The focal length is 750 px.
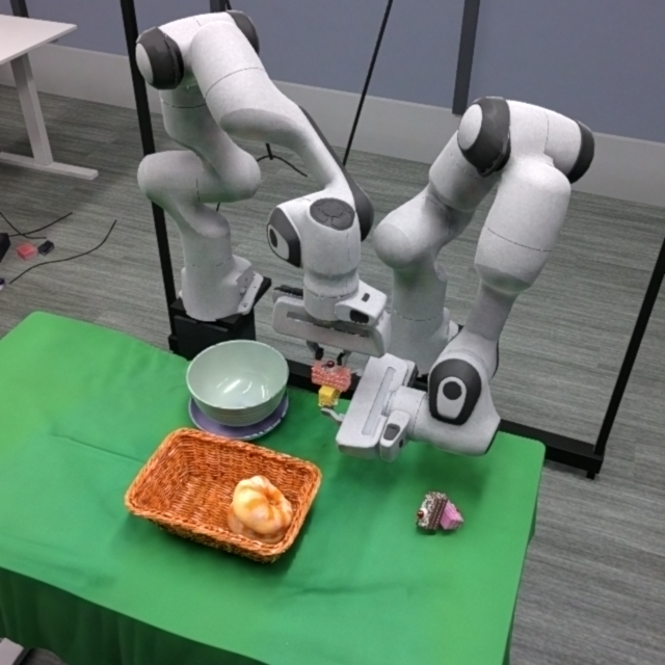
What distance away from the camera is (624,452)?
7.901 ft

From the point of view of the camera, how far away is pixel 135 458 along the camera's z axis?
1.435 m

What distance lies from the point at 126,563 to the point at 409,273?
0.724 m

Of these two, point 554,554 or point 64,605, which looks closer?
point 64,605

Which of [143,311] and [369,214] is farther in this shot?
[143,311]

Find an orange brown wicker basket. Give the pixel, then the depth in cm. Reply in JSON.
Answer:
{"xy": [203, 470], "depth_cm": 138.6}

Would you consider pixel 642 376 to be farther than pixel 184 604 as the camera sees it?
Yes

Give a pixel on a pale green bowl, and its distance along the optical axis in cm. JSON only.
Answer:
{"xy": [238, 378], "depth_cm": 157.3}

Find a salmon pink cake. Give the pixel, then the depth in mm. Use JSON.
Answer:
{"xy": [336, 374], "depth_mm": 1299}

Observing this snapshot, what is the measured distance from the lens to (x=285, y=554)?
1273 millimetres

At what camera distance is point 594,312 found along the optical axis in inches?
117.95

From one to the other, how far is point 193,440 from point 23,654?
906 mm

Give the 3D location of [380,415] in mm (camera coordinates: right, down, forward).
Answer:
(83, 142, 1290)

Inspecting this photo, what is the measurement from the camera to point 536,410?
255.2 centimetres

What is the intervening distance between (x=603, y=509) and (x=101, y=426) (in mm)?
1496

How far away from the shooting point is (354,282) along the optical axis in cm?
117.1

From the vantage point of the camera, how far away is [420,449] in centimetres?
146.4

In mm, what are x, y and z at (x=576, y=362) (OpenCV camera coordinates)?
(892, 108, 2755)

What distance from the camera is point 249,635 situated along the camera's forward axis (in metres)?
1.158

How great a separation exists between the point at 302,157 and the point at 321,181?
0.053 metres
